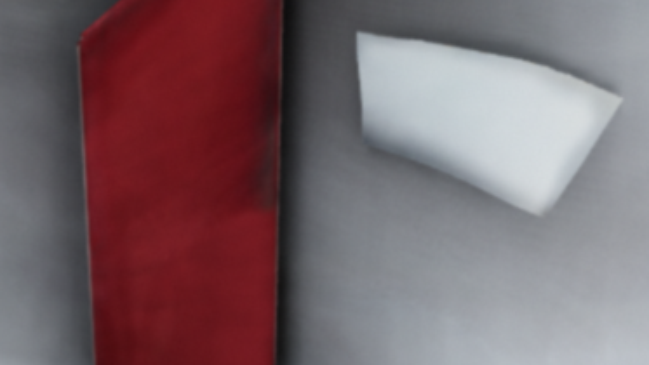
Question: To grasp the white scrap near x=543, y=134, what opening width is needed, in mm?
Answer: Approximately 22 millimetres.

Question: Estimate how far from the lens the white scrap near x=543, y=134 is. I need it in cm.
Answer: Its depth is about 18.2 centimetres.

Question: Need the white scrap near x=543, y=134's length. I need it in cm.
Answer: 4.3 centimetres.

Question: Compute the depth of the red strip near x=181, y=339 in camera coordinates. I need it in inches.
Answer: Roughly 7.5 inches from the viewpoint.

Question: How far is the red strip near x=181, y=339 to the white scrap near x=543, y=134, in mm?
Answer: ~73 millimetres

